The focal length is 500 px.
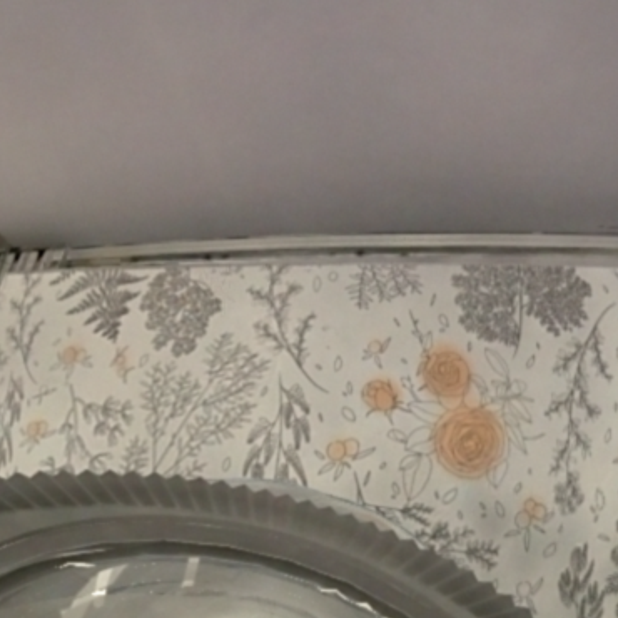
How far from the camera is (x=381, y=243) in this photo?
1.113 feet

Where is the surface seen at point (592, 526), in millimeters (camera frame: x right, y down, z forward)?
(150, 113, 215)

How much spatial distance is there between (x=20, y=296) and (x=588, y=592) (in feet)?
1.418

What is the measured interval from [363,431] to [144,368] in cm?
14.2

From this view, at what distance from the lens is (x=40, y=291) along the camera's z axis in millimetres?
347

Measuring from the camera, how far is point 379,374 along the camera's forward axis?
27.6 cm

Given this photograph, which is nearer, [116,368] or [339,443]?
[339,443]

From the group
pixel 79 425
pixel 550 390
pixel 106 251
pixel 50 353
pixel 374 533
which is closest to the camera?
pixel 374 533

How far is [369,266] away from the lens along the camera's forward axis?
31.1cm

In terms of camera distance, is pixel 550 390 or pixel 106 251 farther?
pixel 106 251

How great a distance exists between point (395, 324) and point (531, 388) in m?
0.088

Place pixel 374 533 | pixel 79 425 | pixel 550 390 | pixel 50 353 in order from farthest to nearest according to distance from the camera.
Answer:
1. pixel 50 353
2. pixel 79 425
3. pixel 550 390
4. pixel 374 533

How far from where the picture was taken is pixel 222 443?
27.0 cm

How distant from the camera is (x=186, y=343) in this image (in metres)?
0.305

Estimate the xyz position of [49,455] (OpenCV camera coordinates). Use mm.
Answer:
(-167, 95, 281)

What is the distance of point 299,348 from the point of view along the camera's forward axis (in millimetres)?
291

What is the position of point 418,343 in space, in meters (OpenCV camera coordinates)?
(0.063, 0.020, 0.281)

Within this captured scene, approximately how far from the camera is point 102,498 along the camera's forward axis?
1.7 cm

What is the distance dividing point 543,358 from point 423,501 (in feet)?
0.350

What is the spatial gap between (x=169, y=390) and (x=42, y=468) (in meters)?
0.103

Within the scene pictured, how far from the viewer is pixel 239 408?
10.98 inches

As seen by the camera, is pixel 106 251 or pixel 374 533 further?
pixel 106 251

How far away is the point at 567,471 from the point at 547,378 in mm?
54
